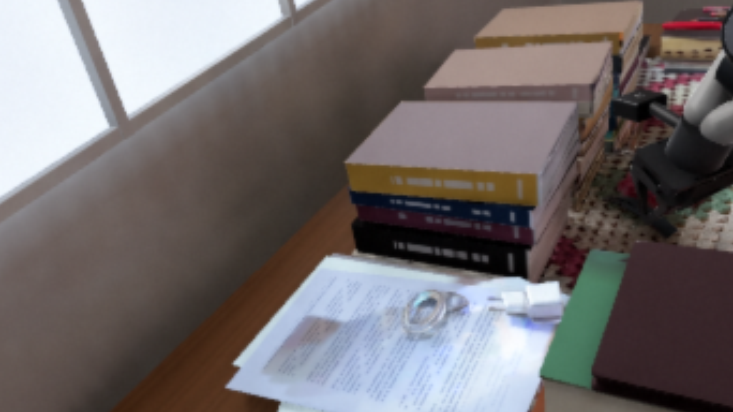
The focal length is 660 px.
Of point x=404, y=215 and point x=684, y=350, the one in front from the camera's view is point x=684, y=350.
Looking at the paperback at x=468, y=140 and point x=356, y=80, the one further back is point x=356, y=80.
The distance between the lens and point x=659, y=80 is 1.209 metres.
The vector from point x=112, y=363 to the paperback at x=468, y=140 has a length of 0.529 metres.
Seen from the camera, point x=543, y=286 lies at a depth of 0.679 metres.
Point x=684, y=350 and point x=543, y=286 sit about 0.209 metres from each other.
